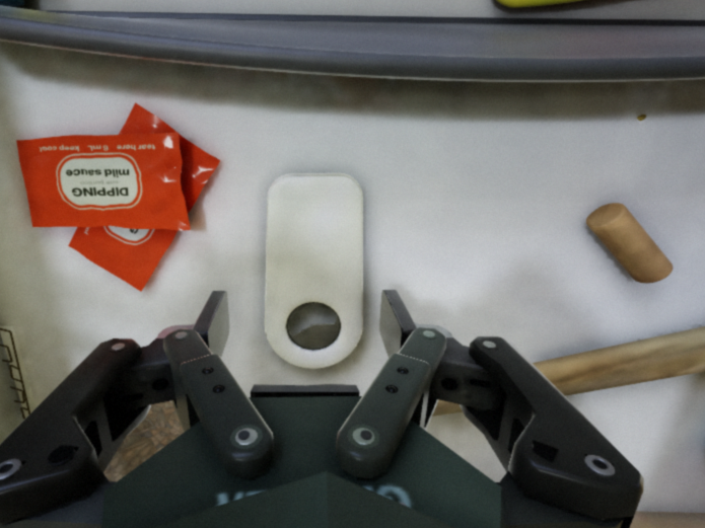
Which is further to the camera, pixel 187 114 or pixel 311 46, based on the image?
pixel 187 114

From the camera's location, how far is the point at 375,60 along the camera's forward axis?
0.125 m

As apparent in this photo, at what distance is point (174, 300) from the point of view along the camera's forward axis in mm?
196

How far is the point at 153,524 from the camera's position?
0.071m

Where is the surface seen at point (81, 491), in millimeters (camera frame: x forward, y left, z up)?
(79, 59, -49)

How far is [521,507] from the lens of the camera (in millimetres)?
90

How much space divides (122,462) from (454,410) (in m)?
0.169

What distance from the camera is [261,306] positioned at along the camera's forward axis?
8.01 inches

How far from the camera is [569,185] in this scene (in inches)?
7.90

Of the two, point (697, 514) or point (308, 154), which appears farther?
point (697, 514)

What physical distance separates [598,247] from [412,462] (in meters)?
0.172

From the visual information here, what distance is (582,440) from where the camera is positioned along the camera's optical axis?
9.7cm

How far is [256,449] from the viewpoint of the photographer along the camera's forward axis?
8.1cm

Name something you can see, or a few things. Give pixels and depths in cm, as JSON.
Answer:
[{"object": "red packets", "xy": [114, 193], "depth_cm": 16.3}, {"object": "white bottle opener", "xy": [328, 249], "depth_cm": 18.7}, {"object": "cork", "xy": [644, 261], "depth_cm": 20.1}]

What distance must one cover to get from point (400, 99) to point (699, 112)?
0.134 m

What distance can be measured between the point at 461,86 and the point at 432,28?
0.107 ft

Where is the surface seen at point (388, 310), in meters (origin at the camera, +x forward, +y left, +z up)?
(0.167, -0.013, -0.019)
